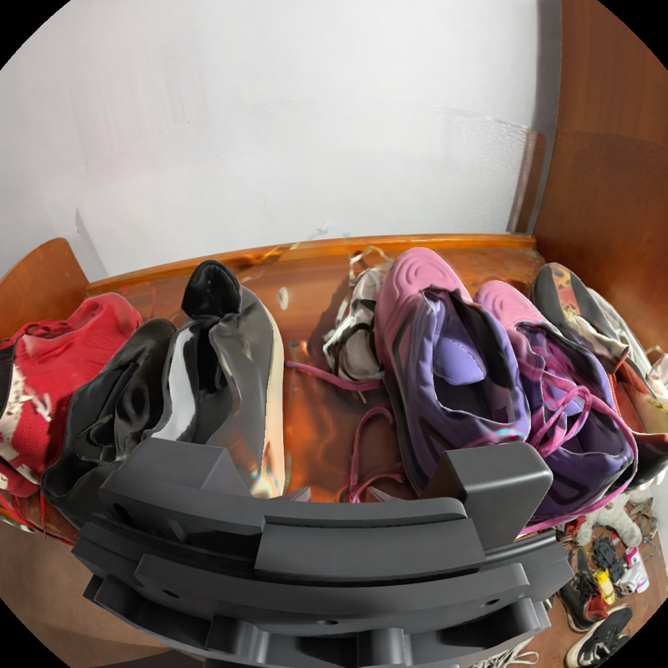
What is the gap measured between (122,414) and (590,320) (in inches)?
19.92

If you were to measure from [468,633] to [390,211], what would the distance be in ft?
1.942

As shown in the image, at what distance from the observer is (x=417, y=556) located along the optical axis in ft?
0.092

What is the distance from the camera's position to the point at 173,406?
20.1 cm

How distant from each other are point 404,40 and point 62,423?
70.8cm

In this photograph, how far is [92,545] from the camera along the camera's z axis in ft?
0.089

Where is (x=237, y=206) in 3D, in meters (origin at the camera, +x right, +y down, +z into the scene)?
(-0.183, -0.241, 0.497)

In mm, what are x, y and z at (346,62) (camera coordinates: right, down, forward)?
(20, -435, 328)

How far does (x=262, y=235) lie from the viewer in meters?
0.547

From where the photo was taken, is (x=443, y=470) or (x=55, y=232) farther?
(x=55, y=232)

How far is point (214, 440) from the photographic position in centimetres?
16.1

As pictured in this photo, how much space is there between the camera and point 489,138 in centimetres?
42.1

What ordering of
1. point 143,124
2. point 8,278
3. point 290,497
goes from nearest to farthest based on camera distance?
point 290,497, point 8,278, point 143,124

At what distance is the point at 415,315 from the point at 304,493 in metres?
0.176

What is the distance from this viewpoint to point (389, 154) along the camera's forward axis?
17.79 inches

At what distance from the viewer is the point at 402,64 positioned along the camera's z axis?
1.079 ft

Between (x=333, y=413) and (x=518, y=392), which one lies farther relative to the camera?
(x=333, y=413)
